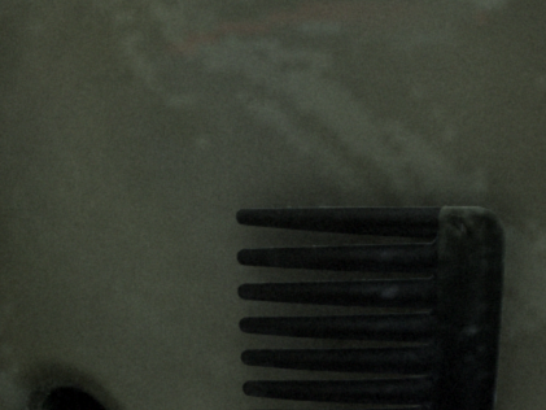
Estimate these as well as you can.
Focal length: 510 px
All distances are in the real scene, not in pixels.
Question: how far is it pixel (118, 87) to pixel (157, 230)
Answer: 4.7 cm

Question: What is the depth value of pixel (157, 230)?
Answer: 16.5 cm

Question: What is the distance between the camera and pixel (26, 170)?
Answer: 16.9 cm

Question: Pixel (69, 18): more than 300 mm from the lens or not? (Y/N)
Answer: N

